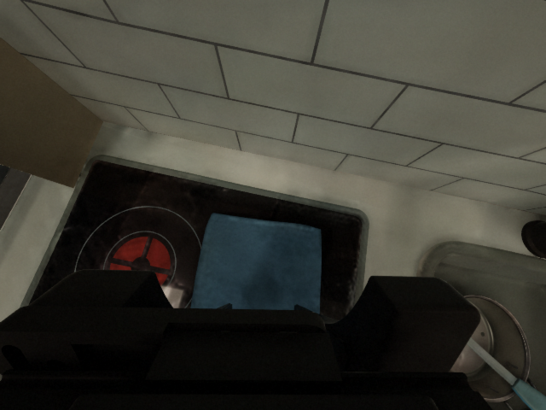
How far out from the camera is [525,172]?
0.480 feet

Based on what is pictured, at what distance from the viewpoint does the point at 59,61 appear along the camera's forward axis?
135mm

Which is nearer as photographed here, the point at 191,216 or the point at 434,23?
the point at 434,23

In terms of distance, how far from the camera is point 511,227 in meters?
0.20

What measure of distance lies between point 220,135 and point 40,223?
182mm

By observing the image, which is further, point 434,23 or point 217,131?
point 217,131

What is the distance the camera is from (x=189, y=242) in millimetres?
180

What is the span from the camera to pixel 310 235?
17.8cm

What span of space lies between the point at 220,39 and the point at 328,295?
7.59 inches

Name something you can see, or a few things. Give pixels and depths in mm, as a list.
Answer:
- ladle [532,401]: 188 mm

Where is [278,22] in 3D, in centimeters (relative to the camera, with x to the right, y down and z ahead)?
(0.2, -7.8, 8.5)

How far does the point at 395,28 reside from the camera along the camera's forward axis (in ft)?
0.26

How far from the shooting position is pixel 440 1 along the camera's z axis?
0.07 m

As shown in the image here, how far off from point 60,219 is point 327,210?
0.25m

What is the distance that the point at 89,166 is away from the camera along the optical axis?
0.19 metres

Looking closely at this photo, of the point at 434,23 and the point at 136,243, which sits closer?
the point at 434,23

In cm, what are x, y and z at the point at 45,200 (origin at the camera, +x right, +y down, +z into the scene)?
(-21.2, -0.4, 18.7)

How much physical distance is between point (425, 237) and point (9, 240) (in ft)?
1.25
